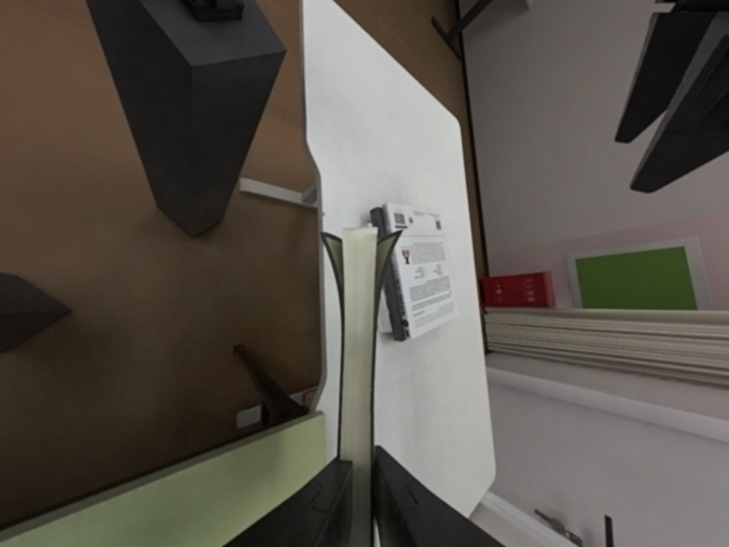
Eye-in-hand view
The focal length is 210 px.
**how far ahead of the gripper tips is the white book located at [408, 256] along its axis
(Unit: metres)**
Still 0.301m.

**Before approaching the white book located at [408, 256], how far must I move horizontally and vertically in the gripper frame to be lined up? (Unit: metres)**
It's 0.085m to the right and 0.142m up.

